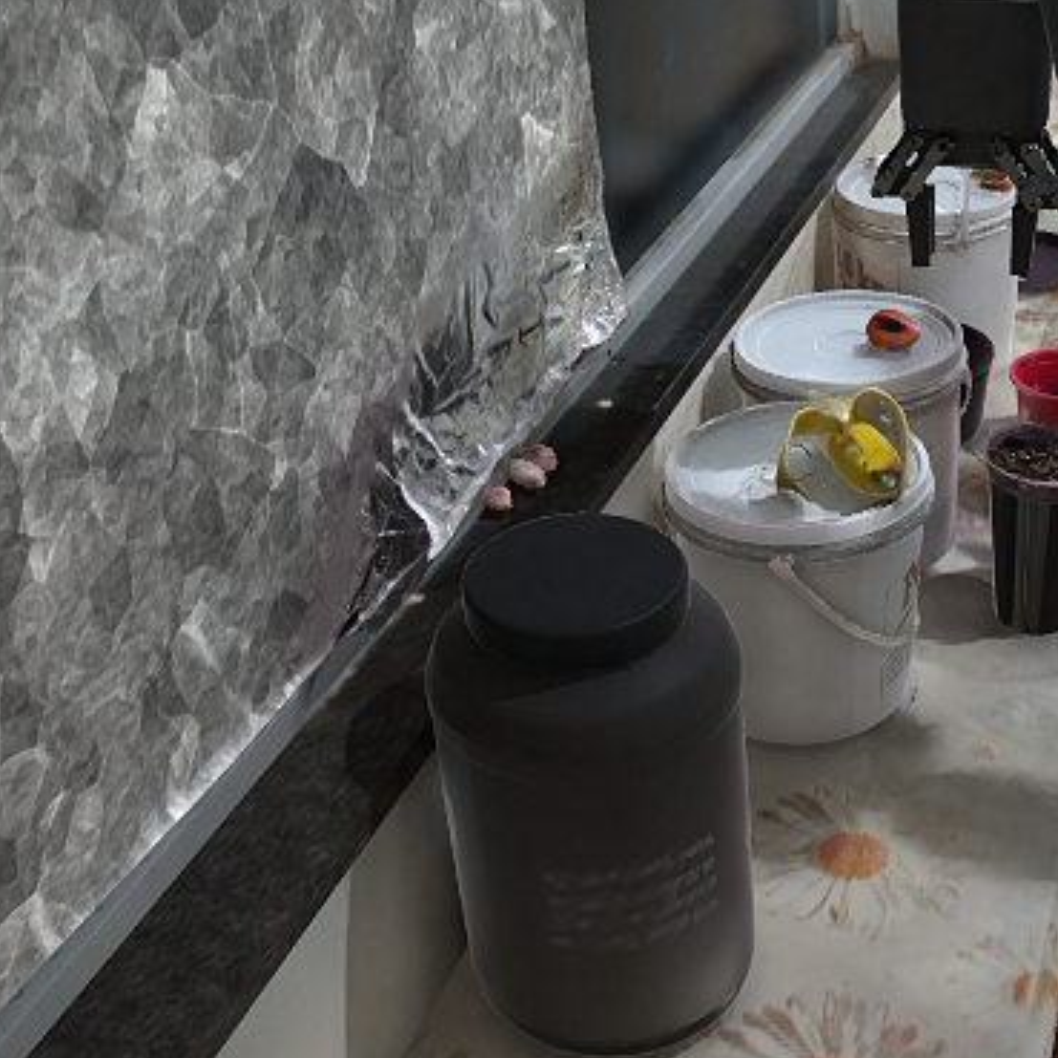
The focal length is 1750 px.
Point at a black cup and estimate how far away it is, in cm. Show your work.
Position in the image: (1050, 529)
Edge pixels: (1045, 424), (1045, 635)
Apparent size = 635 - 424 = 211 px
Physical size ~ 16.0 cm
Depth = focal length * physical size / apparent size = 1750 * 16.0 / 211 = 132.7 cm
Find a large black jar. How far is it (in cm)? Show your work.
Position in the image: (586, 927)
Edge pixels: (450, 836), (748, 806)
Apparent size = sqrt((748 - 450)**2 + (836 - 806)**2) = 300 px
Physical size ~ 16.2 cm
Depth = focal length * physical size / apparent size = 1750 * 16.2 / 300 = 94.5 cm
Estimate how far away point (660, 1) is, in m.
1.451
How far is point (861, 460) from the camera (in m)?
1.148
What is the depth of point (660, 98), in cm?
147.6
